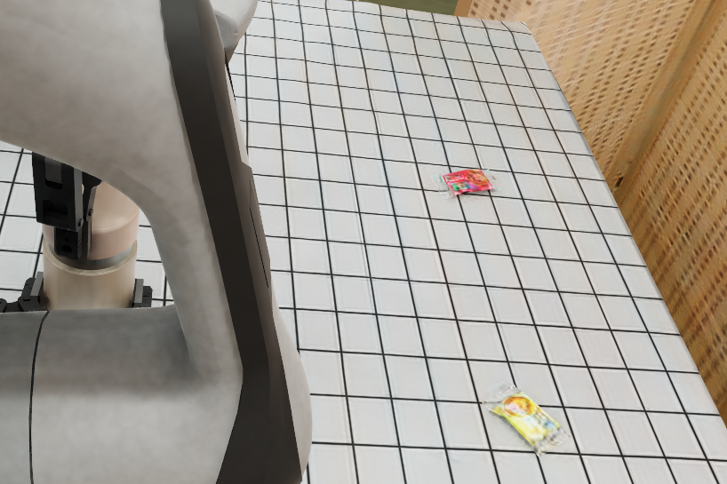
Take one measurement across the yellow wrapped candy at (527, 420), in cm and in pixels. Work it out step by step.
True size ≈ 6.4 cm
Edge pixels: (498, 393), (555, 446)
Size in the image = sqrt((555 - 498)^2 + (446 - 393)^2) = 78 px
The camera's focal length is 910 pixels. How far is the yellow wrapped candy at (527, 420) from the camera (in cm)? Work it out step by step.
Distance from the camera = focal length * true size / size in the image = 910 * 6.4 / 78 = 74.7 cm
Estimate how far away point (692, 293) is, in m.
1.333
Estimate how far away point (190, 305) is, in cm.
32.1
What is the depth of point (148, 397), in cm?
35.6
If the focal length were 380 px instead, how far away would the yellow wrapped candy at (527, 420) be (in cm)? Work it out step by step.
Distance from the camera = focal length * true size / size in the image = 380 * 6.4 / 78 = 31.2 cm
